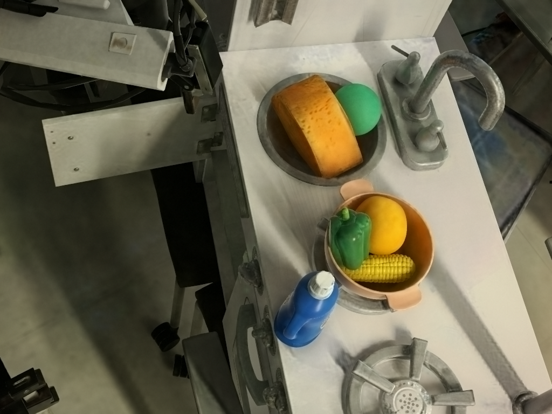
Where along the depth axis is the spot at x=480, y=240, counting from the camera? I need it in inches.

40.0 inches

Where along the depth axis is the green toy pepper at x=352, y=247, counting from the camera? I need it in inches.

34.1 inches

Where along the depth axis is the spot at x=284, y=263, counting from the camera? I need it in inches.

37.8 inches

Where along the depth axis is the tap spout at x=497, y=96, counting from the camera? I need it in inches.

36.6 inches

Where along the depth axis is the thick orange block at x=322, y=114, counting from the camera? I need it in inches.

38.7 inches

